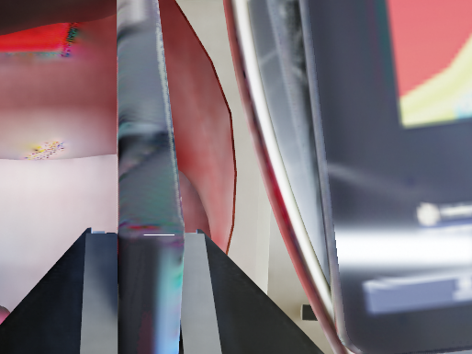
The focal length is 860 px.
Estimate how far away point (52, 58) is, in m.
0.55
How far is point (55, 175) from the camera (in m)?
0.66
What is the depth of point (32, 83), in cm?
56.6
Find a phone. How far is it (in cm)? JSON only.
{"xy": [139, 119], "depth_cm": 16.1}
